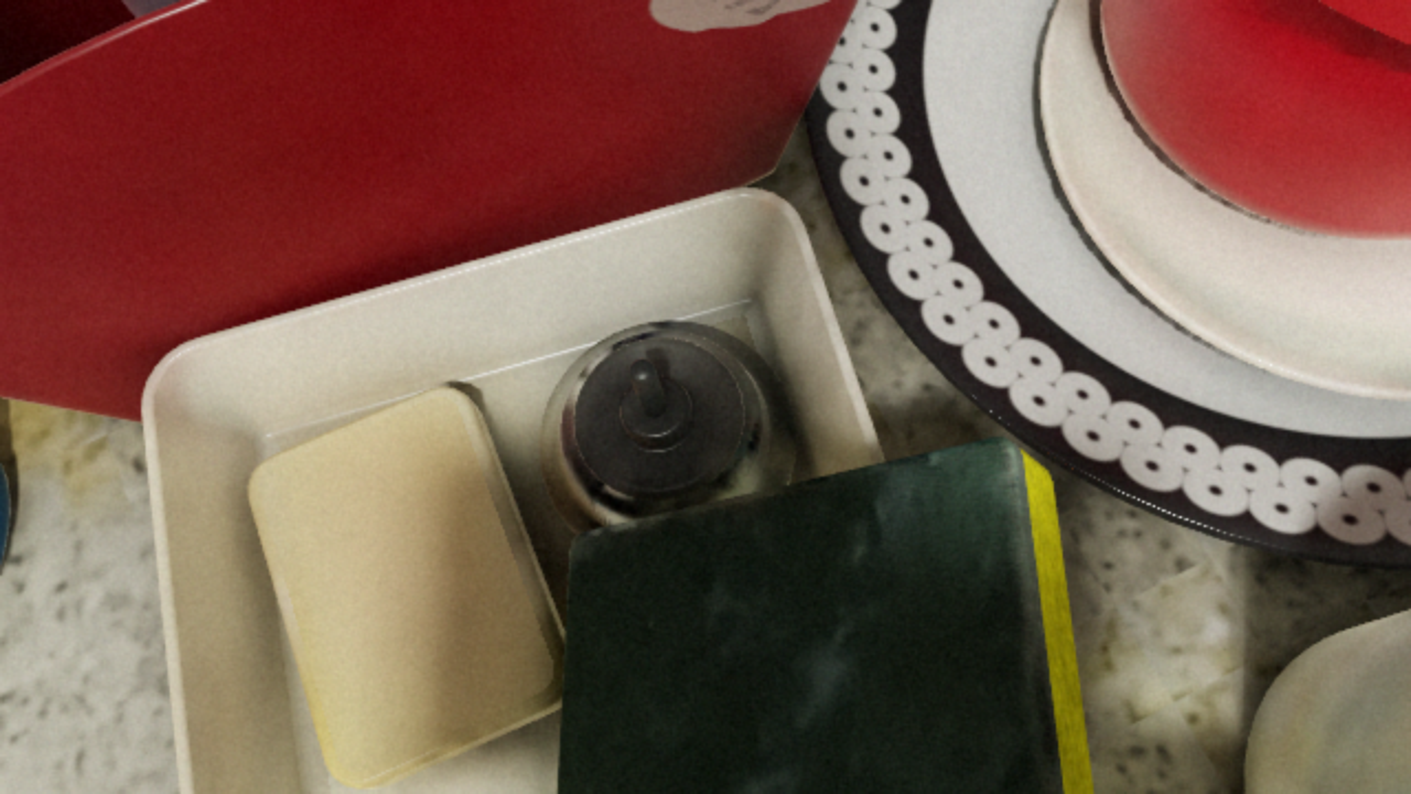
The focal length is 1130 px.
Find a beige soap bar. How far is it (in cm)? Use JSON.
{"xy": [375, 501], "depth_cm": 26.9}
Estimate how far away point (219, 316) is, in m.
0.259
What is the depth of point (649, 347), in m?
0.269
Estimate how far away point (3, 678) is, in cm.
27.9
